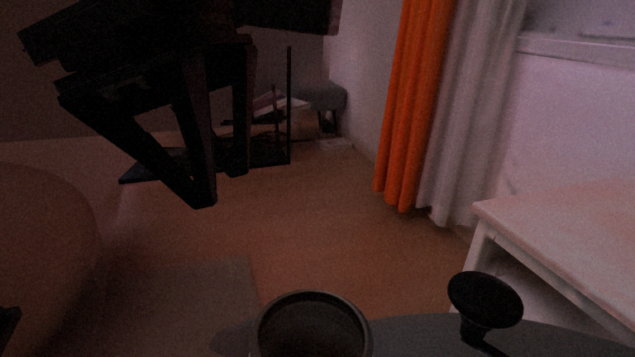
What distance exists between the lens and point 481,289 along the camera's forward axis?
0.589 ft

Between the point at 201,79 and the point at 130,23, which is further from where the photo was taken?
the point at 201,79

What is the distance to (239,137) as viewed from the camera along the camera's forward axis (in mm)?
216

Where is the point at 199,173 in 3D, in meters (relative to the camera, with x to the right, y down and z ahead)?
(-0.062, -0.003, 0.178)

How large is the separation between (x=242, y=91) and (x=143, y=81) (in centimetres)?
6.8

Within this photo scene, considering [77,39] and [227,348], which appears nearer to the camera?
[77,39]

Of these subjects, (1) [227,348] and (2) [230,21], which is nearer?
(2) [230,21]

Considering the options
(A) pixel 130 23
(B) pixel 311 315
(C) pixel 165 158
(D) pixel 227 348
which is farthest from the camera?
(B) pixel 311 315

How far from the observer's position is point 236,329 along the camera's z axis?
9.18 inches

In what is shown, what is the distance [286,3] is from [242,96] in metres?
0.083

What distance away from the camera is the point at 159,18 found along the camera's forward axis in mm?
140

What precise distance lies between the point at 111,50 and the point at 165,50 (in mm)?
26

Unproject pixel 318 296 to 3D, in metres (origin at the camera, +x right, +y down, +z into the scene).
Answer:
(0.001, 0.092, 0.263)

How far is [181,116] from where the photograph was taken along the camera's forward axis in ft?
0.509

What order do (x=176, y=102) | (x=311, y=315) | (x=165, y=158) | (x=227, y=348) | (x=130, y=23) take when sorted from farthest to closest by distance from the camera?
(x=311, y=315), (x=227, y=348), (x=165, y=158), (x=176, y=102), (x=130, y=23)

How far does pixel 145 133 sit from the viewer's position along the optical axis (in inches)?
6.91

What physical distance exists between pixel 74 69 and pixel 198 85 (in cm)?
4.9

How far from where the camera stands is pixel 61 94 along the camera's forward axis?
152mm

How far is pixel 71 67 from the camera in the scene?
0.139 metres

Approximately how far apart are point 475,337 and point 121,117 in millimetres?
220

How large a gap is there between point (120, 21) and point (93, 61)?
22mm

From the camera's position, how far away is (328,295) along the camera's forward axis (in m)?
0.262

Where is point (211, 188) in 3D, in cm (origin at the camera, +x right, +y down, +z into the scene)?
(-5.6, 0.5, 17.7)
